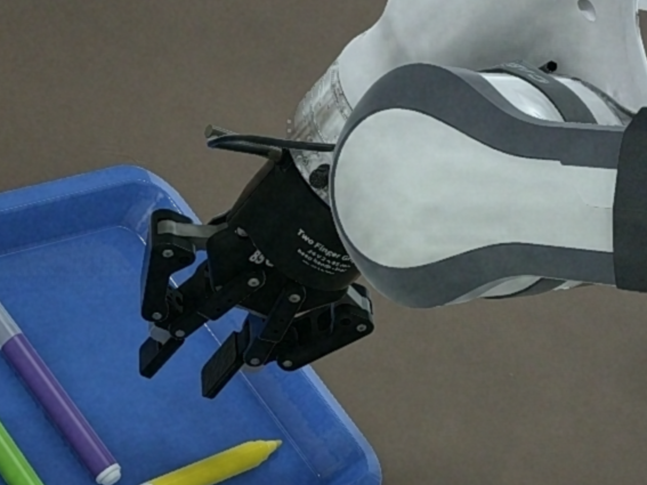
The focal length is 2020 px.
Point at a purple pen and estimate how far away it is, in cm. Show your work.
Location: (24, 364)
Edge pixels: (9, 339), (114, 482)
Span in pixels = √((114 − 9)² + (482 − 339)²) = 177 px
True span ≈ 10.2 cm
Depth = focal length × true span ÷ span in pixels = 2020 × 10.2 ÷ 177 = 116.4 cm
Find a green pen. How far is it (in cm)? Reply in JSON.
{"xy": [6, 452], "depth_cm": 107.8}
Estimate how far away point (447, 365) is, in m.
1.386
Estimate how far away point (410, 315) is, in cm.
139.7
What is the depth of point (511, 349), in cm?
144.2
